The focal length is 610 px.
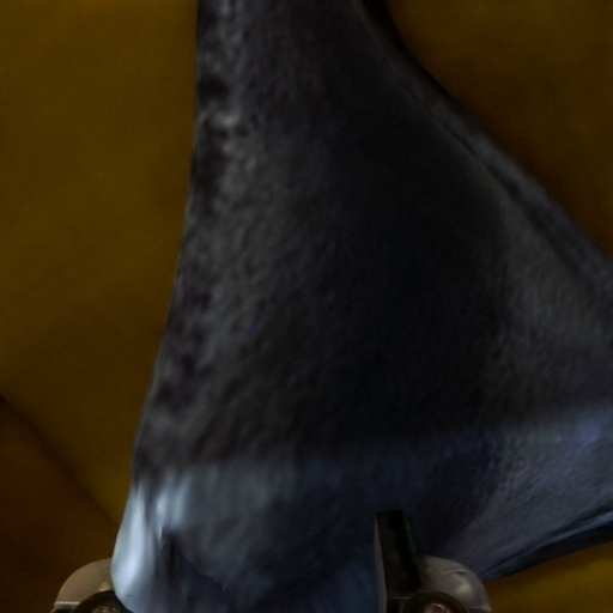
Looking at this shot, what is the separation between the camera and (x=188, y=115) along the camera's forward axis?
171 mm

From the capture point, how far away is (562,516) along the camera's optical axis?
6.15 inches

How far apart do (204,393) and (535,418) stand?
74 millimetres

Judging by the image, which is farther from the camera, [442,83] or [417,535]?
[442,83]

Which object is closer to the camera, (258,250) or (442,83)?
(258,250)

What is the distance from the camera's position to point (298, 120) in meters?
0.114

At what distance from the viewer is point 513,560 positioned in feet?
0.581

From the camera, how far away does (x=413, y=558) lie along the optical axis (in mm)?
114

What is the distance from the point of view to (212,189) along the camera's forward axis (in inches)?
4.43

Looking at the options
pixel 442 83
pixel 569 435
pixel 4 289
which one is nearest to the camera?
pixel 569 435

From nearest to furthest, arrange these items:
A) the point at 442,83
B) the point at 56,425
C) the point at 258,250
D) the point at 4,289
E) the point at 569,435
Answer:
the point at 258,250 < the point at 569,435 < the point at 442,83 < the point at 4,289 < the point at 56,425

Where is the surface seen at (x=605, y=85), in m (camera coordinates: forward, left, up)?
(0.152, -0.074, 0.055)

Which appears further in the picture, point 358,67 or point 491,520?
point 491,520

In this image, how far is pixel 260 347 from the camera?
4.41 inches

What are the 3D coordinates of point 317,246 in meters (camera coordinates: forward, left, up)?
(0.115, -0.002, 0.011)

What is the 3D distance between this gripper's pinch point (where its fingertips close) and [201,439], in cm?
4.7

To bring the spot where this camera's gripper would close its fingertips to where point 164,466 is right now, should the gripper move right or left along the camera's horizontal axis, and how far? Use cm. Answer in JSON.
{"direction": "left", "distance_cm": 1.9}

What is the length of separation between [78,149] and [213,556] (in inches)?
4.95

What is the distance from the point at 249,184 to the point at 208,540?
0.065 m

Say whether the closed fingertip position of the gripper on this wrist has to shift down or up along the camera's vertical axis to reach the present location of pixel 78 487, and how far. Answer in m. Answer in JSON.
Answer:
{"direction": "down", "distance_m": 0.023}

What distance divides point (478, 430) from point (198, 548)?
0.062m

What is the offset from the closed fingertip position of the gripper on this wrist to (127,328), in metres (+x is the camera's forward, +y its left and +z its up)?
(0.057, 0.054, 0.039)

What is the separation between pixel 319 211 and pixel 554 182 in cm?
8.1

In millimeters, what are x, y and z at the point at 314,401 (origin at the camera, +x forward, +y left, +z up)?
(116, -1, -18)

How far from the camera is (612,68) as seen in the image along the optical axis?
150 millimetres

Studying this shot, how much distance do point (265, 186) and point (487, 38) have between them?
8.0 cm

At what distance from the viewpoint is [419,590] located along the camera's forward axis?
10.7cm
